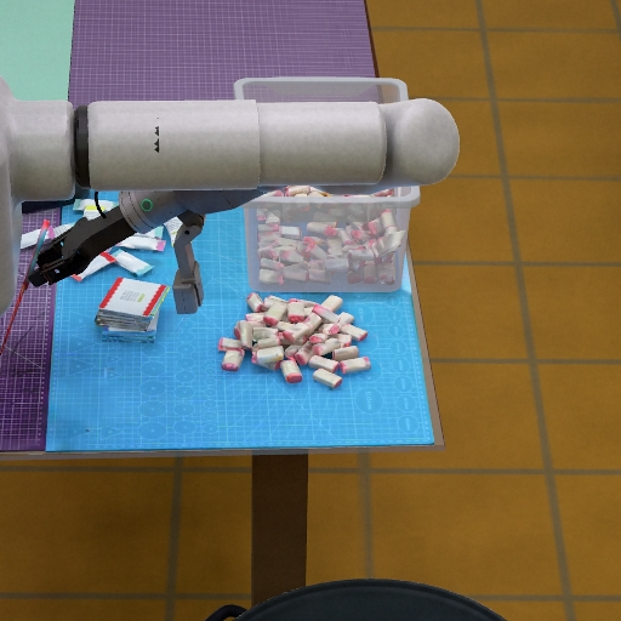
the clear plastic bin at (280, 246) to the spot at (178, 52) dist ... 0.7 m
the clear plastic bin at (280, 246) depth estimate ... 2.8 m
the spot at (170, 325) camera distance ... 2.8 m
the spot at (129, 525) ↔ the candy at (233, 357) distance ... 1.0 m
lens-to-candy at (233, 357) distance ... 2.7 m
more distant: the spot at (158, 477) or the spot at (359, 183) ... the spot at (158, 477)
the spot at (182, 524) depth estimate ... 3.7 m
